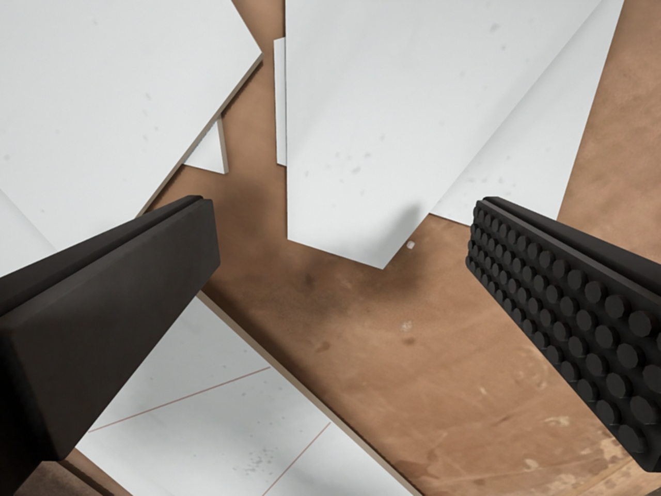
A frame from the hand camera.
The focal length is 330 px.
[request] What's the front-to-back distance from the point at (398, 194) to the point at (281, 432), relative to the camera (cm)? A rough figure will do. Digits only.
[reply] 5
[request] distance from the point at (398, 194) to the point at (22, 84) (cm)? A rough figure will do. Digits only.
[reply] 15
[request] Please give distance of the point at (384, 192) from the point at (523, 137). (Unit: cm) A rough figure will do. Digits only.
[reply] 6
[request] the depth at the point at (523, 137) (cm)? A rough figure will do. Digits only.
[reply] 13
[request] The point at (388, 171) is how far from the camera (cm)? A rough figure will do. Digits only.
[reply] 13
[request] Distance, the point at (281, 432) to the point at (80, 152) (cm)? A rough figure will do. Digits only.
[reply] 17
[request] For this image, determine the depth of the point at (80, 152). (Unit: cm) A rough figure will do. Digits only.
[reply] 13
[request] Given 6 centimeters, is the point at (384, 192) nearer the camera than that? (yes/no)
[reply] no
